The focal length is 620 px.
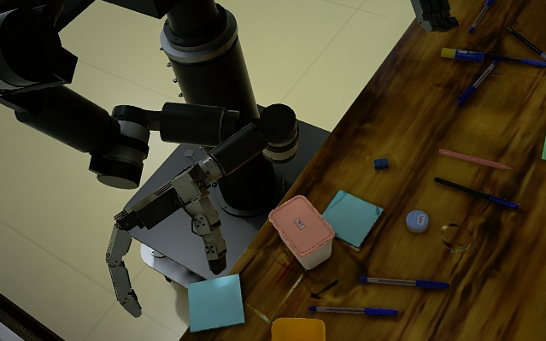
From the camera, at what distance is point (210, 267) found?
93.8cm

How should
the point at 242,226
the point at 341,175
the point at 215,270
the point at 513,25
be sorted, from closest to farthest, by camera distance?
1. the point at 215,270
2. the point at 341,175
3. the point at 513,25
4. the point at 242,226

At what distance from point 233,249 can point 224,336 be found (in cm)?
58.3

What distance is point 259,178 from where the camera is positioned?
5.191 ft

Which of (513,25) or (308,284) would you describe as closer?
(308,284)

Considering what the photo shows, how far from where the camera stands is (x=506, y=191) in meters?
1.115

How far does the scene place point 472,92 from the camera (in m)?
1.265

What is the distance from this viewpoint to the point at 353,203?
1.147 metres

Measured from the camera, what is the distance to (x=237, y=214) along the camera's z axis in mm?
1662

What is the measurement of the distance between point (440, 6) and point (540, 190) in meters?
0.479

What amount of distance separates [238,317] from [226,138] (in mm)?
306

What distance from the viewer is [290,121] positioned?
104.2 cm

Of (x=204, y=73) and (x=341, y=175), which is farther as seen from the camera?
(x=204, y=73)

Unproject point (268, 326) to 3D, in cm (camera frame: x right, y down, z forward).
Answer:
(-0.7, 26.1, 103.0)

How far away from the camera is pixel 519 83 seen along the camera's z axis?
1267 millimetres

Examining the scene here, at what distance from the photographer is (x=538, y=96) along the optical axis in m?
1.237

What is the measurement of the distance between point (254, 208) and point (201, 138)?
2.000 feet

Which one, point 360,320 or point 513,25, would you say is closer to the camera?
point 360,320

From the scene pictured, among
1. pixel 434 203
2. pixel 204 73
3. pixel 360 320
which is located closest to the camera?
pixel 360 320

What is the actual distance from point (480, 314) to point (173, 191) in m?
0.522

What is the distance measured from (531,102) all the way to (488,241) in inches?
13.38

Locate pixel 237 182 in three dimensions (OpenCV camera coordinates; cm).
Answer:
(-9.1, 3.0, 156.7)

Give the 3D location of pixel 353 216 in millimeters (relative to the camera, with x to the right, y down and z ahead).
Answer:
(147, 84, 1130)
